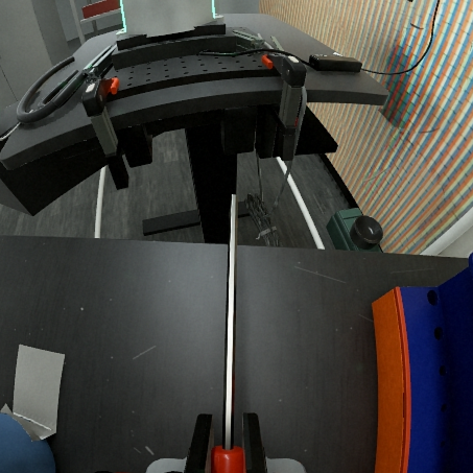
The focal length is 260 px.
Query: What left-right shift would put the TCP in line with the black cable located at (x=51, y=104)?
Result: left 0.244m
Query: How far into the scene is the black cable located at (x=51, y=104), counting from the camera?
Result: about 0.244m
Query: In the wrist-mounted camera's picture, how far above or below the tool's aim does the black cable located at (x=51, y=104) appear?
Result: up 0.275m
